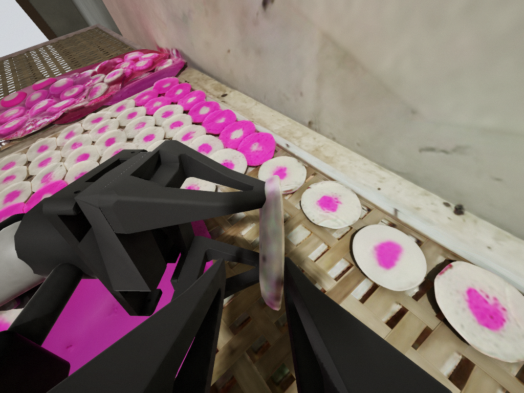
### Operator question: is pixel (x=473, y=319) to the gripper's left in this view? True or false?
False

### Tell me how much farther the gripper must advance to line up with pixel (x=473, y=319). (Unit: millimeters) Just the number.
38

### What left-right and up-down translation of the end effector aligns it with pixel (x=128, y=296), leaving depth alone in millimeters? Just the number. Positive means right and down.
-81, 29

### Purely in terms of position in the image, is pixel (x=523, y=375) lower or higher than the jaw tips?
Lower

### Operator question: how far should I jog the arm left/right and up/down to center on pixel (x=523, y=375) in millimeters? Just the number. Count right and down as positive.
262, 159

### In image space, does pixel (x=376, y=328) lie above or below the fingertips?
Below

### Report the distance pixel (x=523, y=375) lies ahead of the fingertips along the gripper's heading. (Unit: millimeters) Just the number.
14

